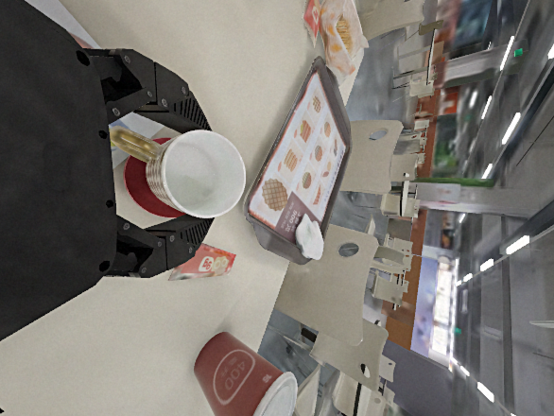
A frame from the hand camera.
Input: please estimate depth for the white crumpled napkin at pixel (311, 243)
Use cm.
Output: 39.7
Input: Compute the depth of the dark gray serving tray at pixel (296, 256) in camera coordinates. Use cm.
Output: 38.7
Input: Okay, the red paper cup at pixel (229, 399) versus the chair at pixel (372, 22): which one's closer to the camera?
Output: red paper cup
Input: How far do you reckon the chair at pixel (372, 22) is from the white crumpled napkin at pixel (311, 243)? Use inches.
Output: 57.7
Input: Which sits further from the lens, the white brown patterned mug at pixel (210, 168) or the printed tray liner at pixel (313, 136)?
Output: printed tray liner
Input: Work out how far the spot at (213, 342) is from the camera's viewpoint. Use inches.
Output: 10.7
